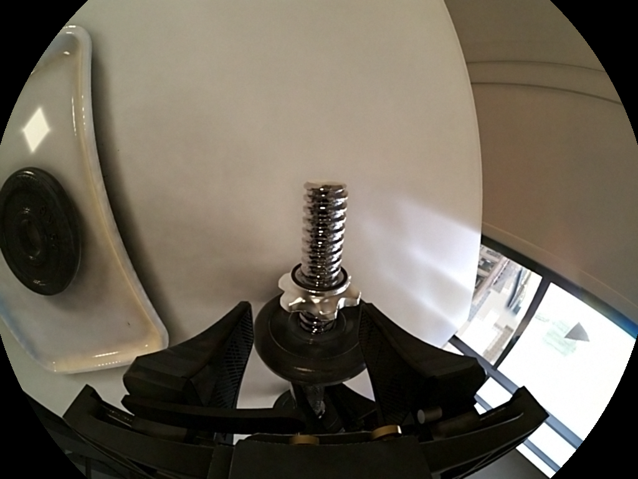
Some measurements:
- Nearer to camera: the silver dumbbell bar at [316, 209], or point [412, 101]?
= silver dumbbell bar at [316, 209]
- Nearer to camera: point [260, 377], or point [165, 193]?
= point [165, 193]
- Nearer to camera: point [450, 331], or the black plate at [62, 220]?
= black plate at [62, 220]
